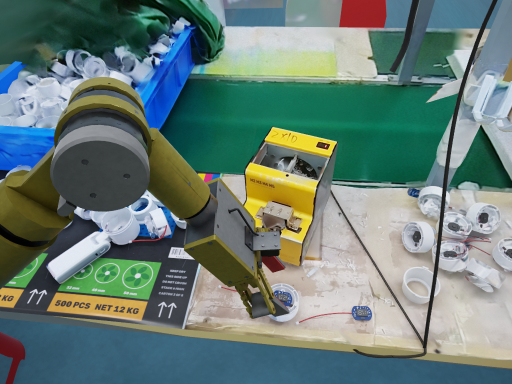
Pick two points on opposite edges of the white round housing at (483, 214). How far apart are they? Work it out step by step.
Physical size: about 5.5 cm
Endpoints: (483, 203), (483, 233)
Apparent size = 233 - 203 = 30 px
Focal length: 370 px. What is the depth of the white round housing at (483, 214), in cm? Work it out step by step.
Distance = focal length * physical size / apparent size = 370 * 5.5 / 30 = 67.8 cm
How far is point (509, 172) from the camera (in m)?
0.764
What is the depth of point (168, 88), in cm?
96.3
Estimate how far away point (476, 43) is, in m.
0.452
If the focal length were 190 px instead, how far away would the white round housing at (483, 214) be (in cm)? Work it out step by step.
Distance = focal length * physical size / apparent size = 190 * 5.5 / 30 = 34.8 cm
